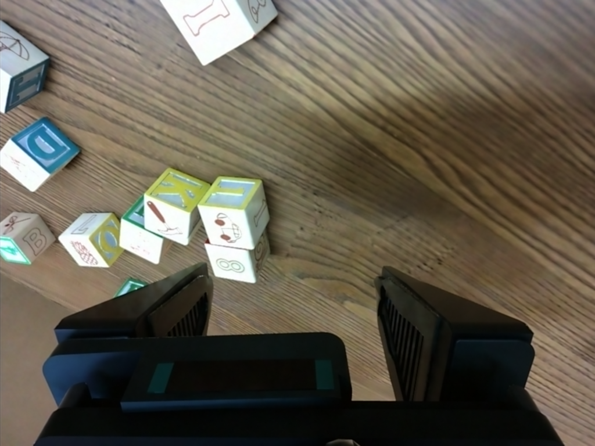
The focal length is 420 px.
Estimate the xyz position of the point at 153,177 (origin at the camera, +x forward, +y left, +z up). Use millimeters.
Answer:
(280, 95, 30)

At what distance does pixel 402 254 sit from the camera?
0.259 metres

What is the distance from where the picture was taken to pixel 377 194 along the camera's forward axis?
235 mm

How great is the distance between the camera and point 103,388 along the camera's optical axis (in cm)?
10.1

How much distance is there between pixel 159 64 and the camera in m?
0.221

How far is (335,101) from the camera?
20.6cm

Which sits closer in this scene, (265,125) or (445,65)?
(445,65)

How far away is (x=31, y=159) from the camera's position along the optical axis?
0.257 metres

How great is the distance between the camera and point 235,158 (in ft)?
0.815

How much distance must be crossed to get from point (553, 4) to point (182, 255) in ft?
0.899

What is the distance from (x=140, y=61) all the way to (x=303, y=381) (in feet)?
0.655

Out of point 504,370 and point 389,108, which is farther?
point 389,108

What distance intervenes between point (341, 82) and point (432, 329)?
12.8cm

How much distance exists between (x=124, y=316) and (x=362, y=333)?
0.807 feet

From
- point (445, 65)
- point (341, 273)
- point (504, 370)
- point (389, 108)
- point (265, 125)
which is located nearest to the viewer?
point (504, 370)

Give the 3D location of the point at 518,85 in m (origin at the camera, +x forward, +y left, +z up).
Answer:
(0.177, -0.092, 0.057)

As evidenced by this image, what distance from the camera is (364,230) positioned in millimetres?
255
